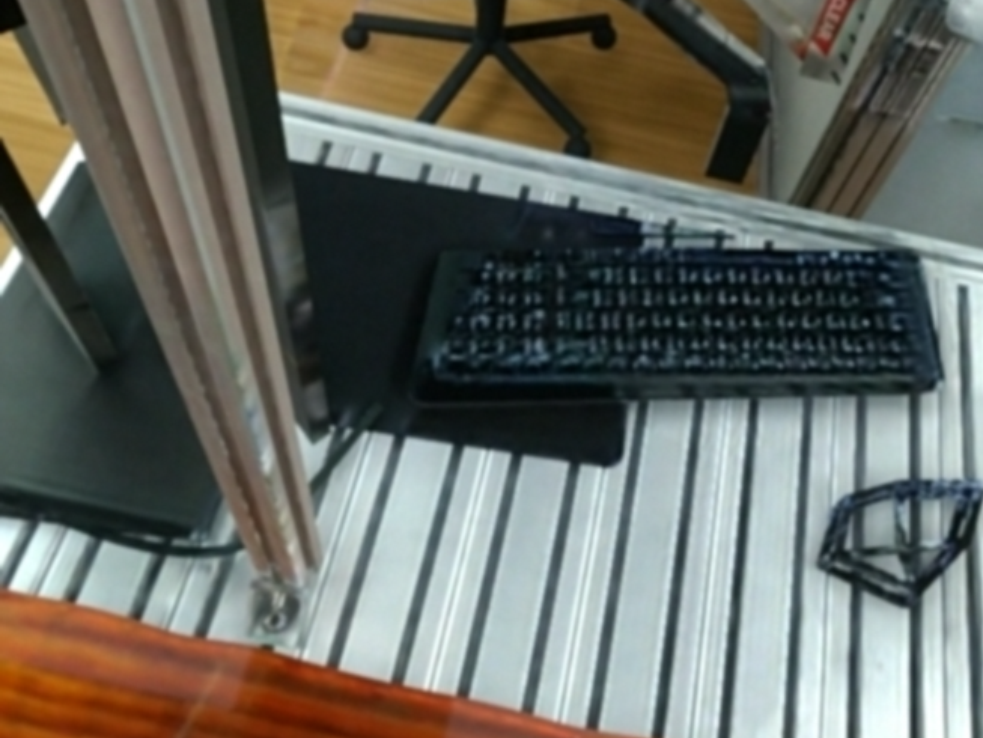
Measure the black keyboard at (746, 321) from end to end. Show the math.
Physical size ≈ 38.5 cm
Edges: (421, 328), (933, 317)
Size in pixels = √((933 − 421)² + (328 − 317)²) = 512 px
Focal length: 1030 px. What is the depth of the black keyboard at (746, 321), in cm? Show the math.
Distance = focal length × physical size ÷ size in pixels = 1030 × 38.5 ÷ 512 = 77.5 cm
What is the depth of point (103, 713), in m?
0.583
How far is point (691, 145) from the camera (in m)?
1.857
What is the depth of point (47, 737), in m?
0.573
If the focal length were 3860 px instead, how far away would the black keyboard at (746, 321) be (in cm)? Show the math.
Distance = focal length × physical size ÷ size in pixels = 3860 × 38.5 ÷ 512 = 290.3 cm
